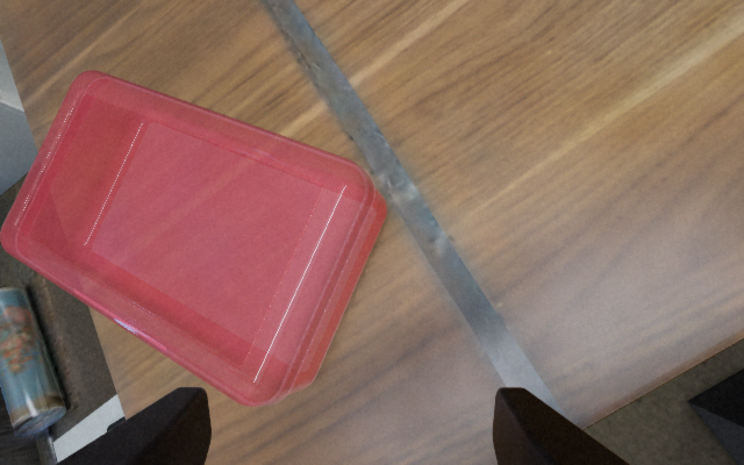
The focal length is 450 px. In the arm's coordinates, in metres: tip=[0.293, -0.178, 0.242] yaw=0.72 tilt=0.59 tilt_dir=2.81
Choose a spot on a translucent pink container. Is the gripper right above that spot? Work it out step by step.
Translucent pink container: at (193, 224)
Going straight down, the gripper lands at: (467, 356)
Gap right in the image ≈ -0.122 m
Gap up in the image ≈ 0.063 m
Image right, in the arm's axes = (cos(yaw), sin(yaw)) = (cos(0.72), sin(0.72)) = (0.752, 0.659)
Image up, in the arm's axes = (-sin(yaw), cos(yaw)) = (-0.659, 0.752)
Move = gap right * image right + gap up * image up = -0.122 * (0.752, 0.659) + 0.063 * (-0.659, 0.752) = (-0.133, -0.033) m
New position = tip + move = (0.293, -0.178) + (-0.133, -0.033) = (0.160, -0.211) m
Length of the move = sqrt((-0.133)^2 + (-0.033)^2) = 0.137 m
Lined up (within 0.02 m)? 0.137 >= 0.02, so no
